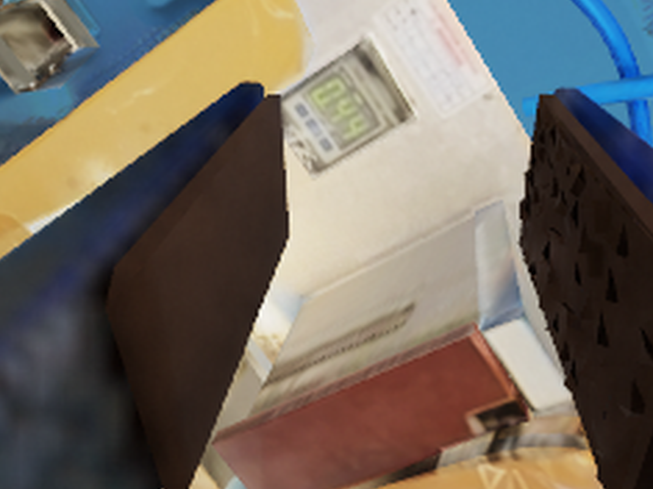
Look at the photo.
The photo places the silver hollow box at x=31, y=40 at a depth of 0.345 metres.
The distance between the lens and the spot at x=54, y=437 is 0.037 metres.
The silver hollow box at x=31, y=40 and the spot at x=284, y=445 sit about 0.311 metres from each other.
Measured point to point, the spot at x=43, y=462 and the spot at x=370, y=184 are 0.173 metres apart.
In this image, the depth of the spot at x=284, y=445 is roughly 0.162 metres.
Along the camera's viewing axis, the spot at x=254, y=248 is 0.070 metres out.
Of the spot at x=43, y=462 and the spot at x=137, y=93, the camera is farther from the spot at x=137, y=93.
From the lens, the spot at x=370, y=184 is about 0.202 metres away.
